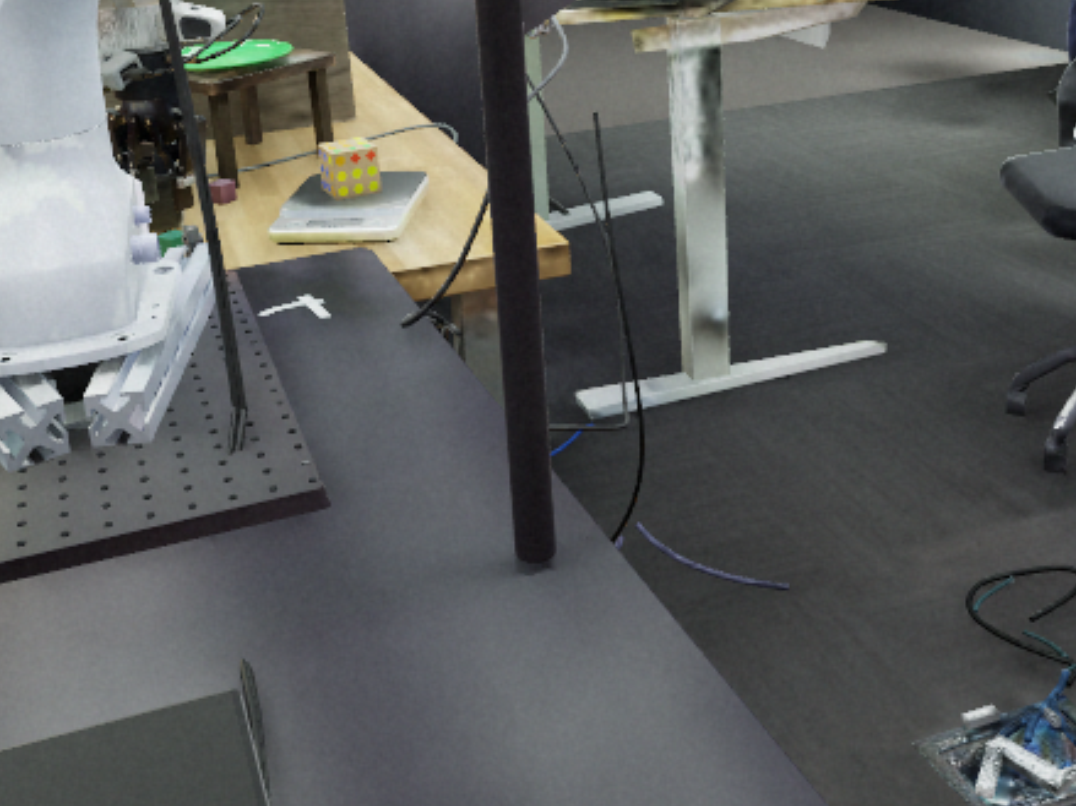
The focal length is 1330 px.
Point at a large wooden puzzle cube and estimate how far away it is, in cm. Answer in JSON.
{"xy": [361, 175], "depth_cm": 154.7}
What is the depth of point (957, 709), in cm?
174.8
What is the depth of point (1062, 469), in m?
2.277
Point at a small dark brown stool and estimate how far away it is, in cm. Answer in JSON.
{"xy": [312, 64], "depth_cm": 175.6}
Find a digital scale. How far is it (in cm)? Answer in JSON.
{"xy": [322, 226], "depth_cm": 147.7}
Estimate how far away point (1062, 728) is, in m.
1.689
